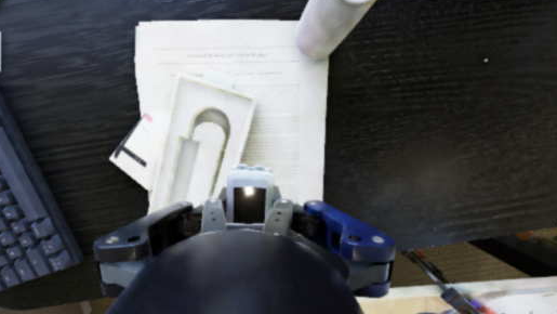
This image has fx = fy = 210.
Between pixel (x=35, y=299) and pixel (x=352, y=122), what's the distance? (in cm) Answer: 51.7cm
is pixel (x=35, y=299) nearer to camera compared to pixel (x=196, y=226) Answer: nope
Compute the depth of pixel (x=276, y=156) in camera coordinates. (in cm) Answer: 27.6cm
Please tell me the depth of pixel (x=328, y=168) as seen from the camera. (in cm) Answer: 28.9cm
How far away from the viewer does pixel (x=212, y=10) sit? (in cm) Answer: 24.8cm
